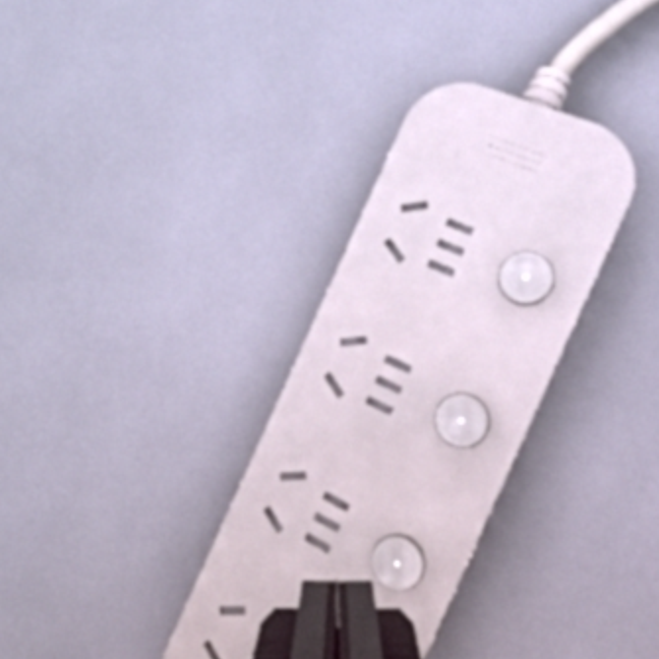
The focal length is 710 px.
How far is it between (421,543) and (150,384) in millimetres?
113

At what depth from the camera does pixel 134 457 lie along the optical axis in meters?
0.255

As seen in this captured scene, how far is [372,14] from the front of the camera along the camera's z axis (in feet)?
0.796

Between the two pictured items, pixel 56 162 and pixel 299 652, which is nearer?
pixel 299 652

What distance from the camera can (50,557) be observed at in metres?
0.261

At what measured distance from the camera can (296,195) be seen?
0.246 m

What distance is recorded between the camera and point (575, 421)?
21.9cm

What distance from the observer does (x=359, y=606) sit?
129 millimetres

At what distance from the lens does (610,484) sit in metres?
0.215

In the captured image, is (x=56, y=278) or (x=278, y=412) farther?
(x=56, y=278)

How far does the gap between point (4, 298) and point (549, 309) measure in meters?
0.200

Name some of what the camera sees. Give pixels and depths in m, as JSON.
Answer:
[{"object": "white power strip", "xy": [451, 274], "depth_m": 0.200}, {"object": "white power cord", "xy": [624, 14], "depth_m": 0.204}]

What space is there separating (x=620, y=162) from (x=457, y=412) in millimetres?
80

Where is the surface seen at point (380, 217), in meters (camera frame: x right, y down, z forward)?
(0.015, -0.033, 0.205)

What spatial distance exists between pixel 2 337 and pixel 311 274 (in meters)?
0.123

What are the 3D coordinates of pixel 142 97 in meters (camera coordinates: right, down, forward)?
(-0.070, -0.087, 0.263)

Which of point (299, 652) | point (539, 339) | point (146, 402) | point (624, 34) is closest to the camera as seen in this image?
point (299, 652)

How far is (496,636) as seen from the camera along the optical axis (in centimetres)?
22.1
